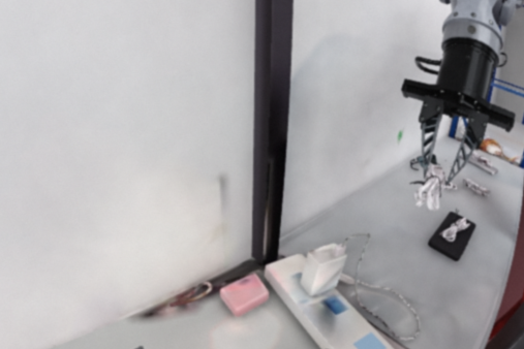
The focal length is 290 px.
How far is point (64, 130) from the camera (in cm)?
22.5
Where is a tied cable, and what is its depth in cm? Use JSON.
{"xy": [440, 179], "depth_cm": 25.7}
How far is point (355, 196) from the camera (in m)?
0.626
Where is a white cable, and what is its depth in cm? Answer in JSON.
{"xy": [351, 281], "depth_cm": 40.2}
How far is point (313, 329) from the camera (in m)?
0.315
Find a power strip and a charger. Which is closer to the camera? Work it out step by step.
Power strip: pixel (361, 344), depth ≈ 28.6 cm
Charger: pixel (314, 279), depth ≈ 34.0 cm
Compare the depths: 28.6 < 34.0
Closer: power strip
